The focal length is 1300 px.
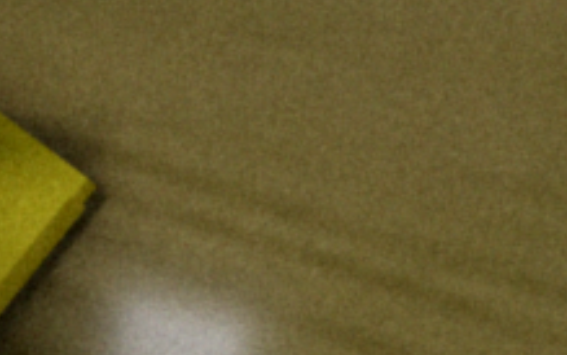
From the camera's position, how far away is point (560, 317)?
214 millimetres

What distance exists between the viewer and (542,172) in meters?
0.222

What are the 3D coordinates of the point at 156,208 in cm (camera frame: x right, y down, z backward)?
(-2.2, 0.5, -23.3)

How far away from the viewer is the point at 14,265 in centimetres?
22.6

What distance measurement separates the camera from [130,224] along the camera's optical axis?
0.233m

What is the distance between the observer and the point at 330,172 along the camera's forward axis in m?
0.229

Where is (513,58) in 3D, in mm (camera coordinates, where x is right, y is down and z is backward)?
(41, -21, -229)

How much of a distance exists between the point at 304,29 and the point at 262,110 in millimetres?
17

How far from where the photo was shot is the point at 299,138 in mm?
232

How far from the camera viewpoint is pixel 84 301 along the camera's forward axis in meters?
0.230

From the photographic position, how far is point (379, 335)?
0.718 ft

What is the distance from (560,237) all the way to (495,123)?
0.023m

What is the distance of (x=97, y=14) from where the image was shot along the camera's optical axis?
24.6 cm

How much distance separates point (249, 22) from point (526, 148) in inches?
2.22

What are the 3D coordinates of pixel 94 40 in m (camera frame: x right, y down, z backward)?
(-0.035, -0.026, -0.245)
